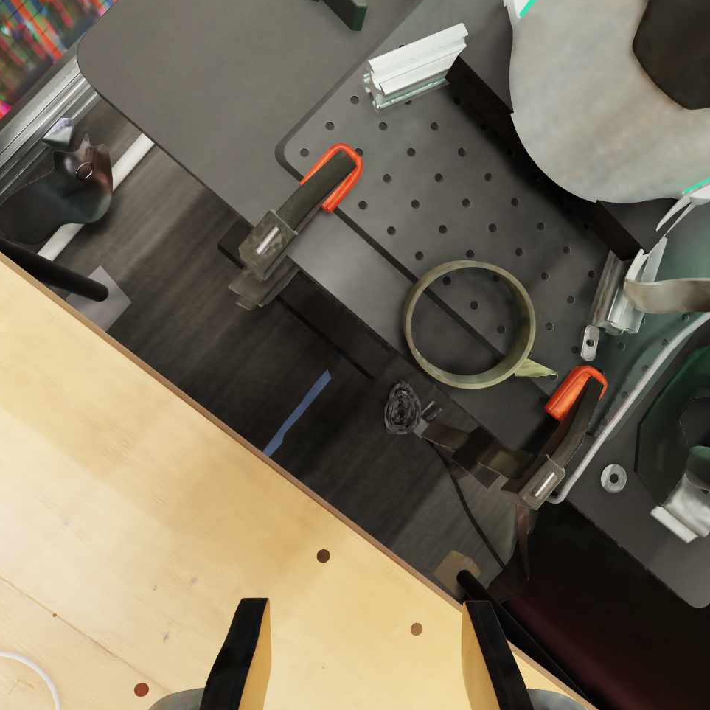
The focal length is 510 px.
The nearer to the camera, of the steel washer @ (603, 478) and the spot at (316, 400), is the steel washer @ (603, 478).
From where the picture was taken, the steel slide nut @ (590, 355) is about 36 centimeters away.
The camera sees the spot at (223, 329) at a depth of 116 centimeters.
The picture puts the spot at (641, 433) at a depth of 38 centimeters.
